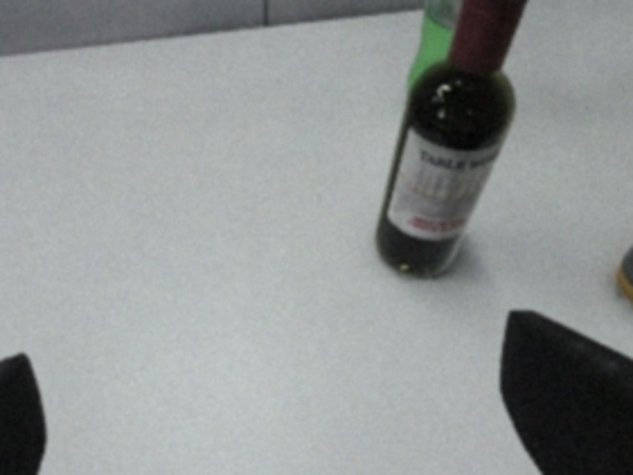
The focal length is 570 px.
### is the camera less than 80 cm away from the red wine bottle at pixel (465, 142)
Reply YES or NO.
YES

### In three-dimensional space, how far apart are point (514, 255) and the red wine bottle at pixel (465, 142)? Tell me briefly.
From point (514, 255) to the red wine bottle at pixel (465, 142) it is 16.7 cm.

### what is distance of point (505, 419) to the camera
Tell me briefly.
Along the camera's viewing axis, point (505, 419) is 38.8 cm out.

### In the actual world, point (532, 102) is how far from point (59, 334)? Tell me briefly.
Taking depth into account, point (532, 102) and point (59, 334) are 47.9 cm apart.

